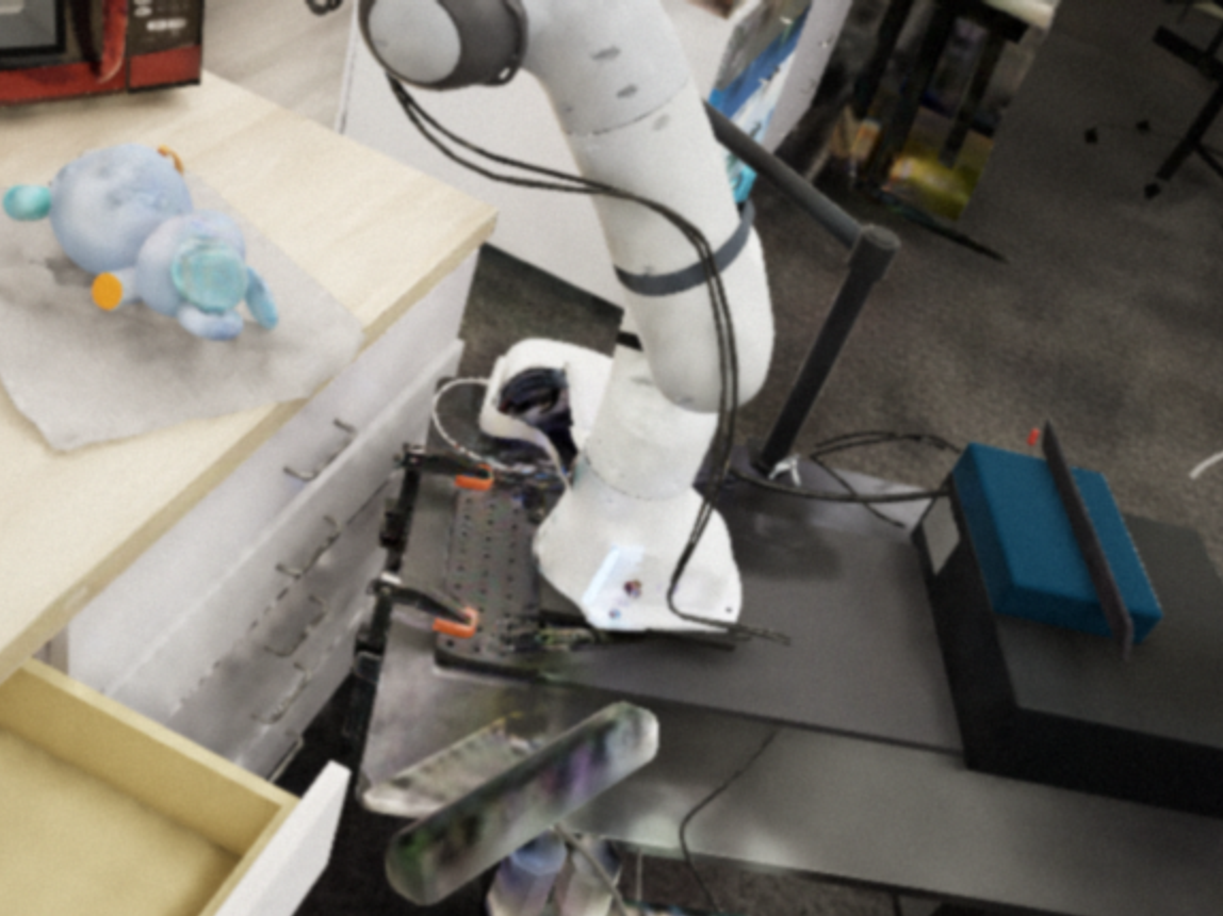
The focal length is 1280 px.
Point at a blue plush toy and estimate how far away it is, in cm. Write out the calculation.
Pixel: (150, 229)
Opposite edges: (96, 304), (193, 206)
Apparent size = √((193 − 96)² + (304 − 206)²) = 138 px
Physical size ≈ 13.4 cm
Distance from the camera = focal length × physical size ÷ apparent size = 1280 × 13.4 ÷ 138 = 124.3 cm
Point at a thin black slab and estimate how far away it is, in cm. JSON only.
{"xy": [1123, 644], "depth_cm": 125.7}
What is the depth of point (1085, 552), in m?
1.358
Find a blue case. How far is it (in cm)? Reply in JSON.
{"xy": [1032, 586], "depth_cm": 130.3}
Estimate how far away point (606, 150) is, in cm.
96.8
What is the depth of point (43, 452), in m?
1.113
